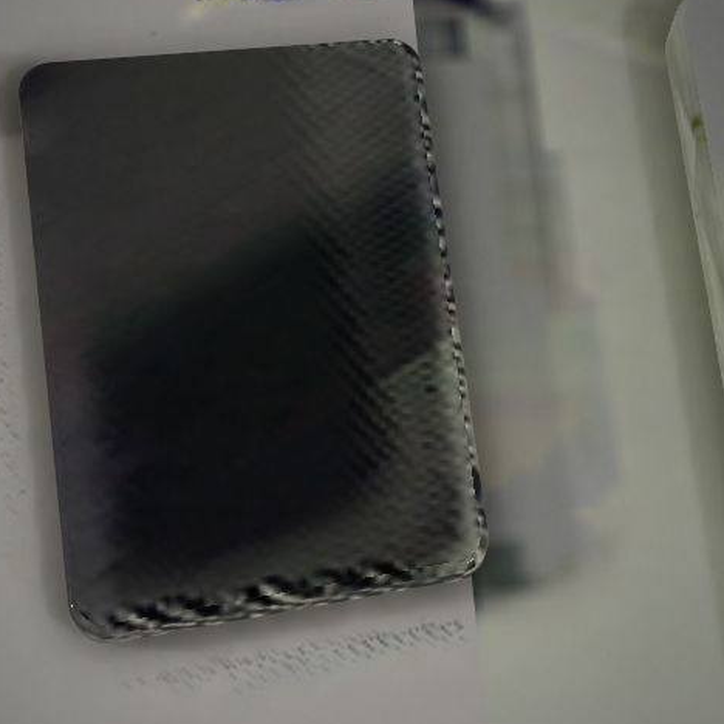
From the viewpoint of this photo, the black phone at pixel column 164, row 271 is 461 mm away.
The direct distance between point column 44, row 339 and the black phone at pixel column 164, row 271 works out to 32 mm.
The distance between the lens and point column 355, row 195 is 471 mm.
The camera sees point column 44, row 296 at a depth of 457 mm.
A straight line from point column 690, row 3 to point column 44, row 296 would be 174 mm long.
